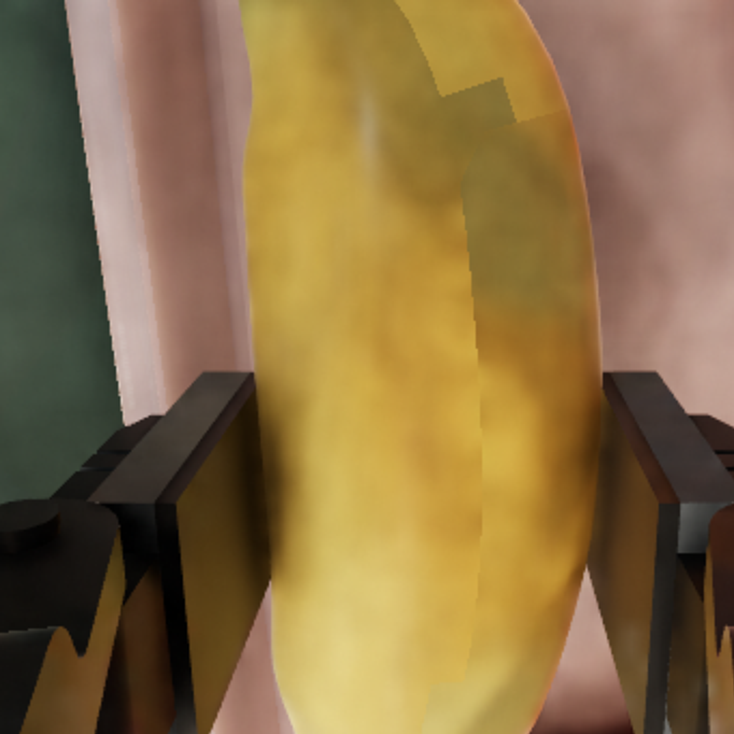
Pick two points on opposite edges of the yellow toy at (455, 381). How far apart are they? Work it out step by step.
Real size ~ 3.3 cm
Edges: (256, 394), (602, 373)
Apparent size = sqrt((602 - 256)**2 + (394 - 373)**2) = 347 px
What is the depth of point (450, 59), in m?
0.08
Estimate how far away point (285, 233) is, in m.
0.09
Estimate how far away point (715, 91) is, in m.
0.12
